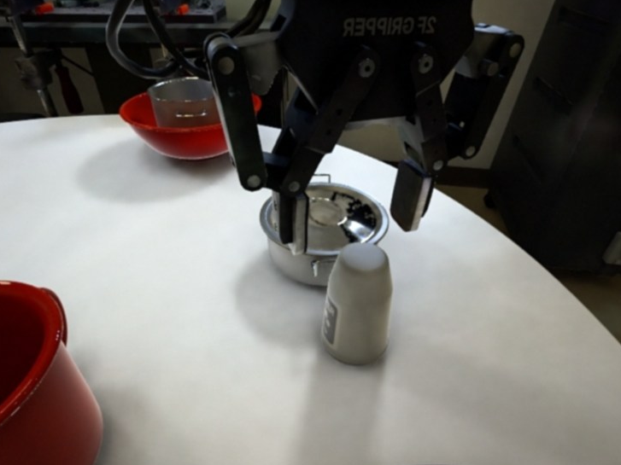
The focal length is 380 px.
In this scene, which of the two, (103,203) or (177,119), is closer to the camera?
(103,203)

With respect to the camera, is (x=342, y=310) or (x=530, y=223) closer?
(x=342, y=310)

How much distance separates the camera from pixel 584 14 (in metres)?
1.098

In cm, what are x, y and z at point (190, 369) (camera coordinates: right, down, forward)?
(-7.3, 8.3, 23.4)

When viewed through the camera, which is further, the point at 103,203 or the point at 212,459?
the point at 103,203

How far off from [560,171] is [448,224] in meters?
0.992

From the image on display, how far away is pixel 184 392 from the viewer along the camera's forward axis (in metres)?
0.222

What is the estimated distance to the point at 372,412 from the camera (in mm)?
215

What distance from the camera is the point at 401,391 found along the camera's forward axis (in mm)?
225

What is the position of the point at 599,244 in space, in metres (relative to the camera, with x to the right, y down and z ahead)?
(0.926, 0.038, 1.236)

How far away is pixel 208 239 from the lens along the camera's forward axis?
0.336 m

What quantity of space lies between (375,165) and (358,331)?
0.273 metres

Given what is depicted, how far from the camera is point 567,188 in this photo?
113.7 cm

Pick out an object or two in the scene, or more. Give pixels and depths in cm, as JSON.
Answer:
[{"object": "grey container", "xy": [365, 310], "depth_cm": 21.1}]

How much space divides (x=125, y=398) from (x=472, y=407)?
19.7 cm

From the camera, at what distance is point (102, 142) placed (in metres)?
0.493

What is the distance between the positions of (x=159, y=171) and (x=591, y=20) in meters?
1.255

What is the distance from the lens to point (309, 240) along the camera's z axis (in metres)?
0.278
